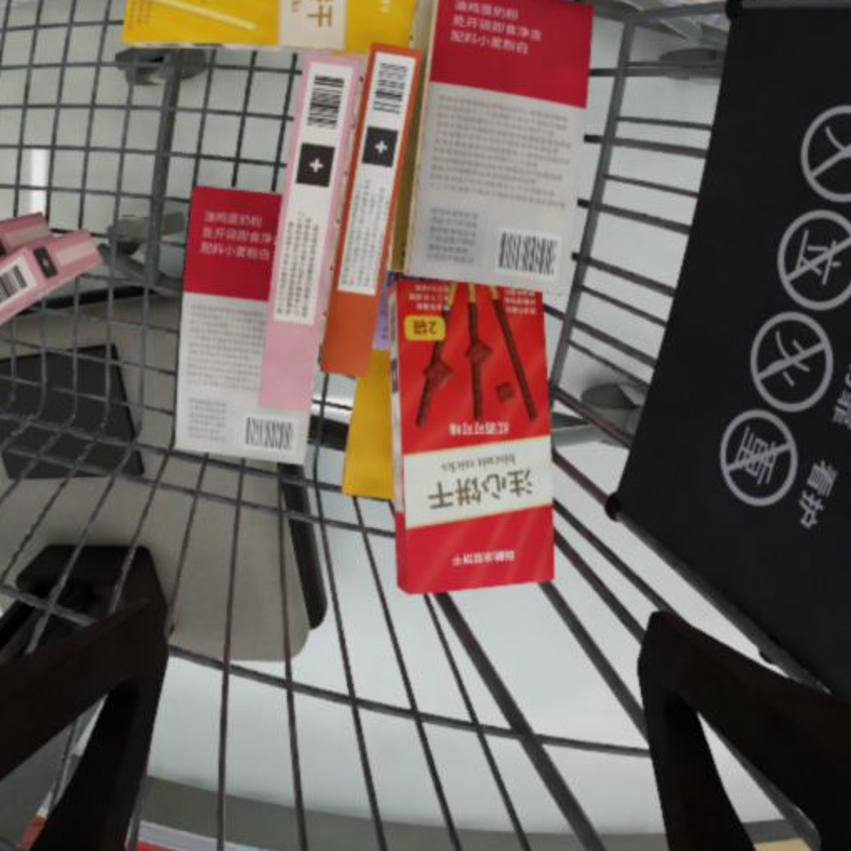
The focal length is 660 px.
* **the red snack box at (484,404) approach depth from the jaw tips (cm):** 21.9
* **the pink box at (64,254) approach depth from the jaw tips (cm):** 22.9
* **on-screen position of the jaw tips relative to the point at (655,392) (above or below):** below
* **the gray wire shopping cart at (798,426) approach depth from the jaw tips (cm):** 10.0
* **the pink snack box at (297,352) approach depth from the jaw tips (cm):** 18.4
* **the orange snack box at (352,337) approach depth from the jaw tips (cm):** 20.9
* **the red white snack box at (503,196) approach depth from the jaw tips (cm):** 23.3
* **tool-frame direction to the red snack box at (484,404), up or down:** down
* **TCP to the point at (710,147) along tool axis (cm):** 17.1
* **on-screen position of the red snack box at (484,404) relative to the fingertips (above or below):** above
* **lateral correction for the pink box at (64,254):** left
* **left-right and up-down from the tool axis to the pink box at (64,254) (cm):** left 18.6 / up 4.2
